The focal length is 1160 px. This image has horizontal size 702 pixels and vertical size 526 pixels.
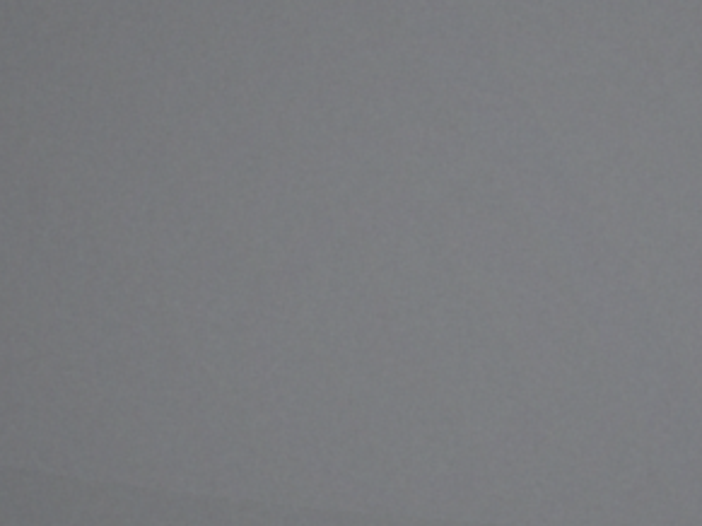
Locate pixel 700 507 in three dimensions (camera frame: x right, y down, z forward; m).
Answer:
(0.012, 0.009, 0.040)

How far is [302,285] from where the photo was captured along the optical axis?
38mm

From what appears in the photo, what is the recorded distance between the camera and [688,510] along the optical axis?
40 mm

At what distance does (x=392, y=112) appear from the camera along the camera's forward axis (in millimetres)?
39

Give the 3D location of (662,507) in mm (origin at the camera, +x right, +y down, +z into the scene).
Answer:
(11, 9, 40)

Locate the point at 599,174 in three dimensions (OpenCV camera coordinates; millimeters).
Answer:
(9, -3, 40)

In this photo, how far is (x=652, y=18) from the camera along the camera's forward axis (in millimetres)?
41

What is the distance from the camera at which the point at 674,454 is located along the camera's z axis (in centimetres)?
4.0

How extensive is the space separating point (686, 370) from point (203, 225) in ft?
0.057

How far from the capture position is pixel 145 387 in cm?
3.6

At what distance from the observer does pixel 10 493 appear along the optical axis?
0.110 ft

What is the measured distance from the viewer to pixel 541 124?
0.132 feet

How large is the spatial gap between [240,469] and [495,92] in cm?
1.5

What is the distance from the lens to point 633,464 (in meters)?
0.040
